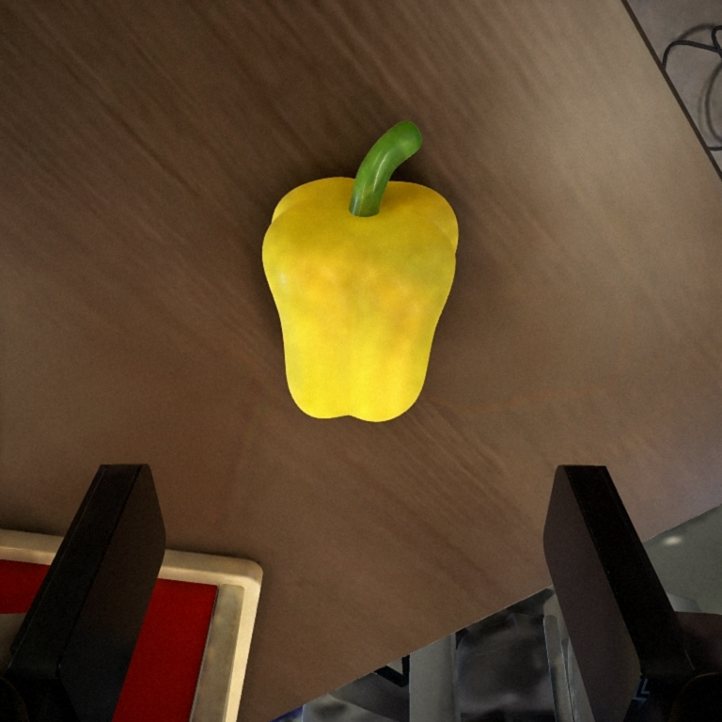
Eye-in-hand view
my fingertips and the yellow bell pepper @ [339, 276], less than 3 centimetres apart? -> No.
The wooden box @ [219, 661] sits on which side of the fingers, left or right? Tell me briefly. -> Looks like left.
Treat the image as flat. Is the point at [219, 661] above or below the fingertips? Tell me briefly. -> The point at [219, 661] appears below the fingertips in the image.
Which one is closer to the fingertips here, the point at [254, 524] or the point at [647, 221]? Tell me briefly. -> It's the point at [647, 221] that's closer.
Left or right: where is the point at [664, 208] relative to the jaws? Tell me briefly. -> right
